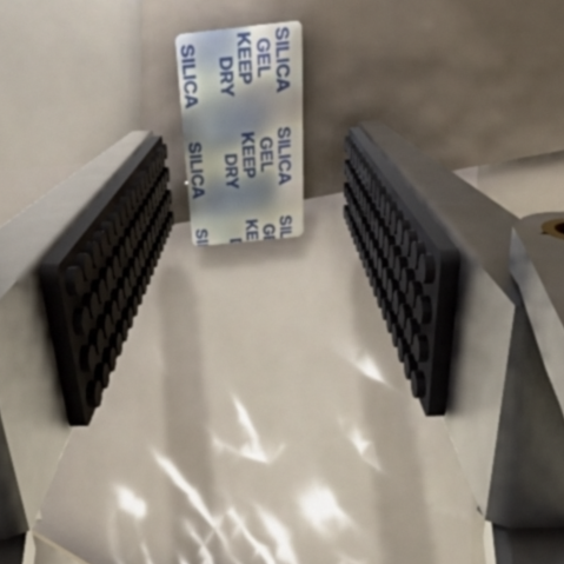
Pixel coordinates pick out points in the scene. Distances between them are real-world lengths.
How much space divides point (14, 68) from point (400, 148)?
0.101 m

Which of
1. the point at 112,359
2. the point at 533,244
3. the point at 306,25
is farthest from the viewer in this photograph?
the point at 306,25

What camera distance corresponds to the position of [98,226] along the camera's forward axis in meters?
0.078

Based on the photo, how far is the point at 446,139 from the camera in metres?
0.140

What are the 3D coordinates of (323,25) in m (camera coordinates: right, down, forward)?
(0.008, -0.053, 0.130)

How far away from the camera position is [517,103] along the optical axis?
0.453 ft

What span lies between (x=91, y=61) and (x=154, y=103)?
0.072 ft

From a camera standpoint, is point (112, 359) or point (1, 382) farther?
point (112, 359)

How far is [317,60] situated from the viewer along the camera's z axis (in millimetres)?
132

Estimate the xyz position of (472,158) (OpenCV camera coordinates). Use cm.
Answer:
(4.2, -2.8, 14.1)

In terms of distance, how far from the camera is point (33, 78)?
0.490 feet

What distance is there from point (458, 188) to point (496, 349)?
0.106 ft

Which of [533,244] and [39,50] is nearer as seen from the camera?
[533,244]

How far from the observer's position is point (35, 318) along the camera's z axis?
0.061 m

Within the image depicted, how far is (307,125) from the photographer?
0.448ft

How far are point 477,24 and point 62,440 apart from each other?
0.116 meters

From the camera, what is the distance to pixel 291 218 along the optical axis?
0.459 feet
